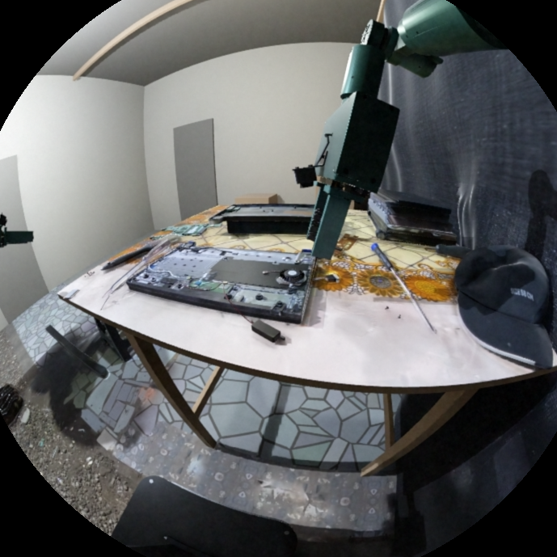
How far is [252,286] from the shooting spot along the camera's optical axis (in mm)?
276

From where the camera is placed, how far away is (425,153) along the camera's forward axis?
733 mm

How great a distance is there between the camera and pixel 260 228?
490mm

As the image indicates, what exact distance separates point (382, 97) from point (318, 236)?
1845mm

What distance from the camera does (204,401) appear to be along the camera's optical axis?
732mm

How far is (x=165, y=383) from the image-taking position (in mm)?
498

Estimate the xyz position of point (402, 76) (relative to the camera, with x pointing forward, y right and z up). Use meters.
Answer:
(0.688, 0.687, 1.119)

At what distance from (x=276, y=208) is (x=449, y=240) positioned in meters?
0.468

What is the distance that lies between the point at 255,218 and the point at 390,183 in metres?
1.691

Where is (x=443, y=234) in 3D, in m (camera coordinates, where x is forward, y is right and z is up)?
(0.393, 0.378, 0.099)

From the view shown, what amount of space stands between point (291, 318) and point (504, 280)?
0.982ft

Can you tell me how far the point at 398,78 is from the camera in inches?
29.60

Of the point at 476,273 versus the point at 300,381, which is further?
the point at 476,273

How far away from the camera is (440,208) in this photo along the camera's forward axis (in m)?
0.378

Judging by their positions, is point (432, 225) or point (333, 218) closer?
point (333, 218)

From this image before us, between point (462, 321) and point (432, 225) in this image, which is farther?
point (432, 225)

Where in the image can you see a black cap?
(491, 289)

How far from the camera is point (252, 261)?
0.337 meters

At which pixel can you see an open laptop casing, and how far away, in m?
(239,263), 0.333 m
